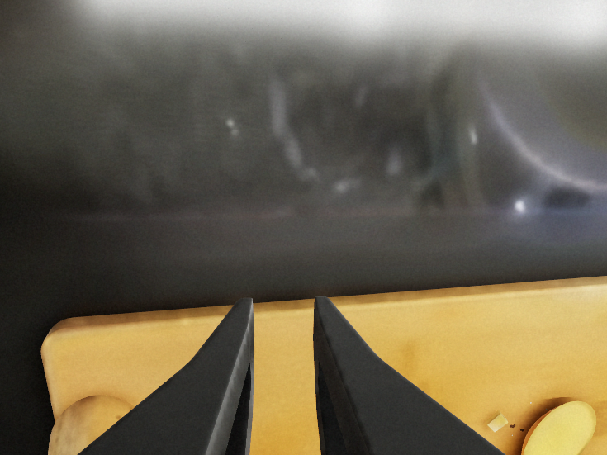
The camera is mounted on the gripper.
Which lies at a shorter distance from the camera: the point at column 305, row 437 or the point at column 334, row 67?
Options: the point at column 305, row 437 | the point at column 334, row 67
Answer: the point at column 334, row 67
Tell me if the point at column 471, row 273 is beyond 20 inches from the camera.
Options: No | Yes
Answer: No
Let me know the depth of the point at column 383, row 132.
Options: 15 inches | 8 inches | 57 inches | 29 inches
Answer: 8 inches
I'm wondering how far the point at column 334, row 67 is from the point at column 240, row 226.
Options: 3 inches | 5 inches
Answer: 3 inches
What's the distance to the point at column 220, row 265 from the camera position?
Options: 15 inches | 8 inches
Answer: 8 inches
